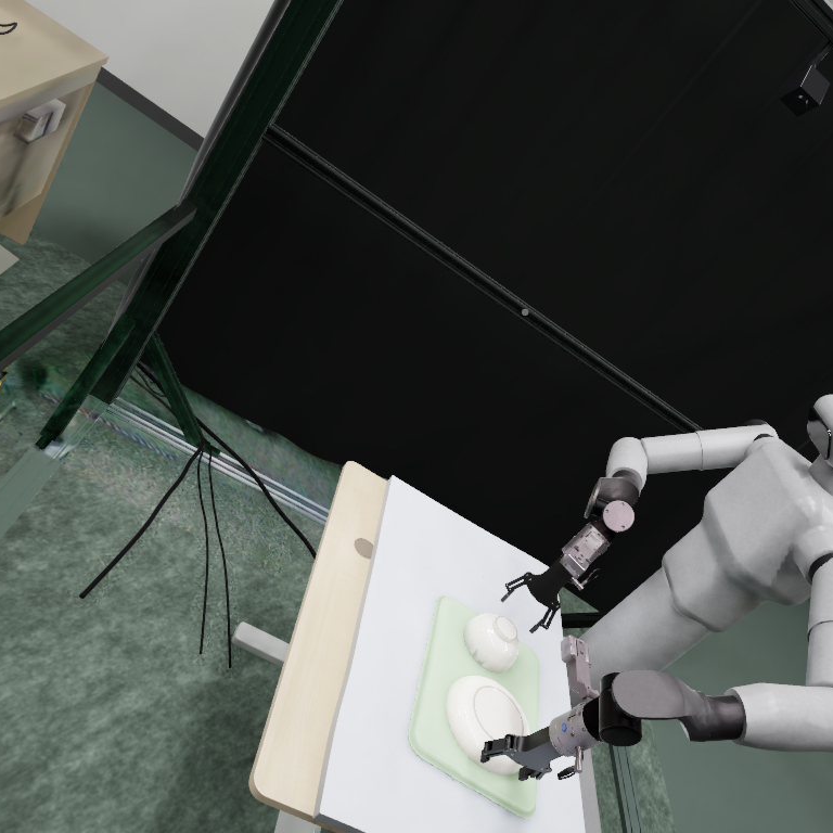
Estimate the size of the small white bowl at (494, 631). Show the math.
Physical size ≈ 11.1 cm
Edges: (471, 619), (514, 662)
Apparent size = √((514 - 471)² + (662 - 619)²) = 61 px
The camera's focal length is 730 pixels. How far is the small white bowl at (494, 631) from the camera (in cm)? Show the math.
Depth = focal length × physical size / apparent size = 730 × 11.1 / 61 = 132.8 cm
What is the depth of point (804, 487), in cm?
137.3
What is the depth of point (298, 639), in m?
1.190
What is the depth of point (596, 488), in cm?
138.7
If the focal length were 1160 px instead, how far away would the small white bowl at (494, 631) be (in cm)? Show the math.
Depth = focal length × physical size / apparent size = 1160 × 11.1 / 61 = 211.1 cm
